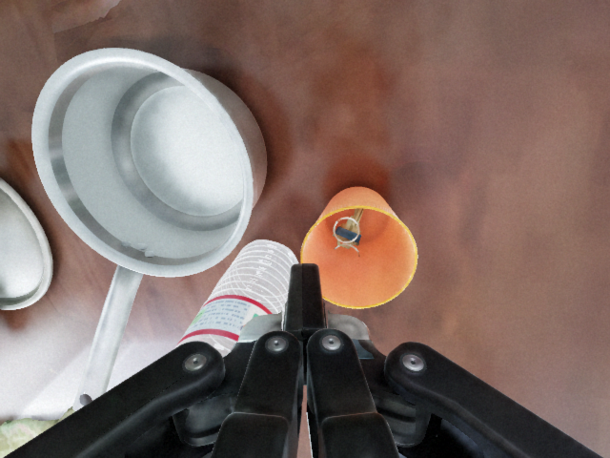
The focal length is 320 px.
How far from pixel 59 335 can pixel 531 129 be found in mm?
552

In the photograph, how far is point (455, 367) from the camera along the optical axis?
2.84 inches

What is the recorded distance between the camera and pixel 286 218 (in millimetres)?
303

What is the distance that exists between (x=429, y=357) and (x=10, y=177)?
418 mm

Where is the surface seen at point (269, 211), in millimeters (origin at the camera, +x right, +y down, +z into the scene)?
(-33, -16, 302)

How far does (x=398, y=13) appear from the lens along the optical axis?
0.747ft

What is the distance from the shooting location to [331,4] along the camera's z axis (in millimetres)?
231

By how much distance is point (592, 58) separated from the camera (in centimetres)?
22.3

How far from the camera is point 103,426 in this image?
0.060 metres

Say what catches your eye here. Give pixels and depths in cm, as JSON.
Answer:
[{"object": "silver saucepan", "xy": [180, 176], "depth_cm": 29.5}, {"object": "keys", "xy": [352, 233], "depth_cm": 28.0}]

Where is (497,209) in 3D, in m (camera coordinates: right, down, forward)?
(0.162, -0.016, 0.273)

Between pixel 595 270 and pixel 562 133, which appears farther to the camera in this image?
pixel 595 270

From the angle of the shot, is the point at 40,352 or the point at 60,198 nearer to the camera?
the point at 60,198

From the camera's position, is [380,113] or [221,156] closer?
[380,113]

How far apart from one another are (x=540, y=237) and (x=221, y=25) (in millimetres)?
313

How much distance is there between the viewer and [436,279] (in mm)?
307

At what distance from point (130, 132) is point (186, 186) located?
2.58 inches

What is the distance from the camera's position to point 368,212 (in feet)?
0.943
